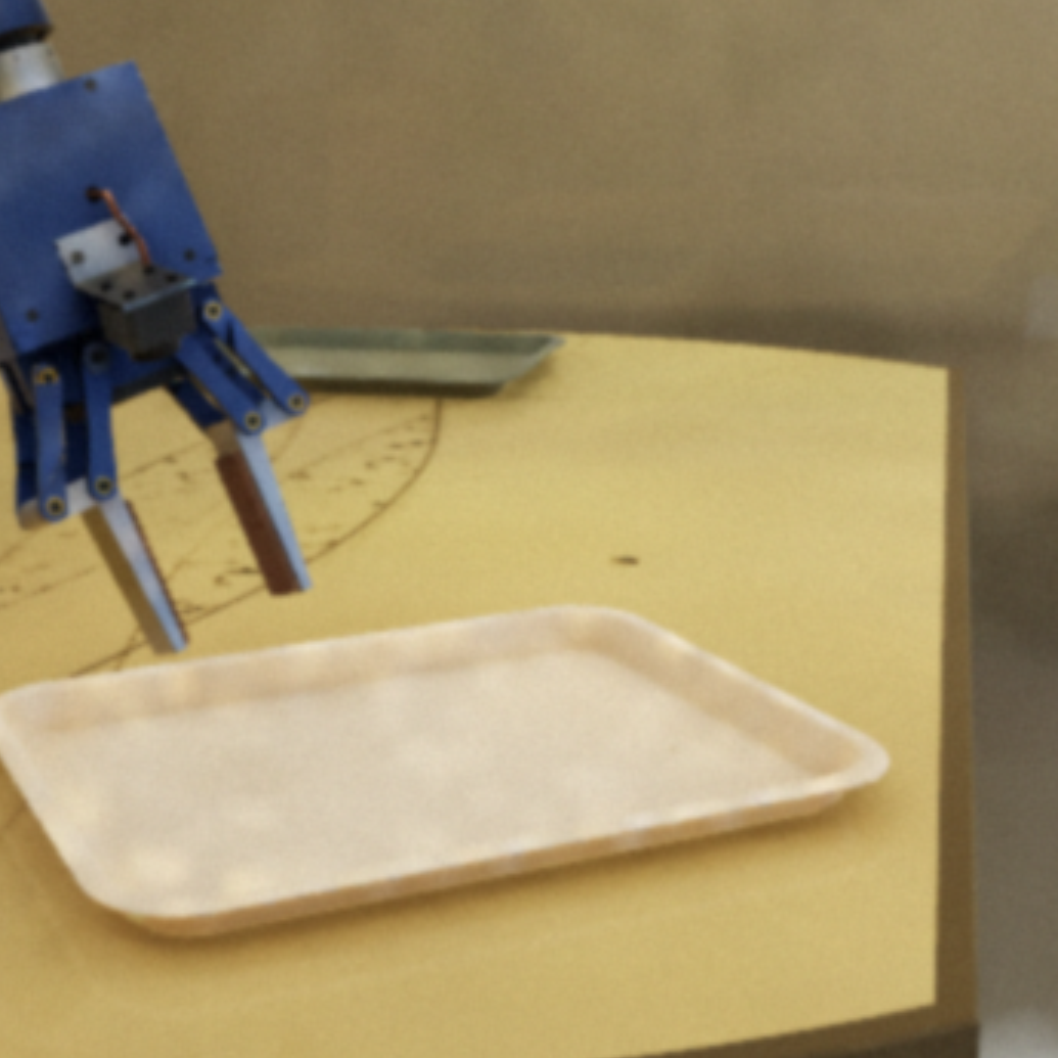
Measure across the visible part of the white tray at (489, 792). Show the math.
Physical span: about 30.4 cm
Opposite edges: (40, 821), (812, 705)
Span in the image = sqrt((812 - 40)^2 + (821 - 705)^2) = 781 px
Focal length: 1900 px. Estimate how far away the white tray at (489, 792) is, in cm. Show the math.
Depth = focal length * physical span / span in the image = 1900 * 30.4 / 781 = 74.0 cm
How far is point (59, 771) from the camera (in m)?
0.746
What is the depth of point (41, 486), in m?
0.625
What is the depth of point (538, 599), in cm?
95.5
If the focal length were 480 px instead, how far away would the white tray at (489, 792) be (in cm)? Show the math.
Depth = focal length * physical span / span in the image = 480 * 30.4 / 781 = 18.7 cm
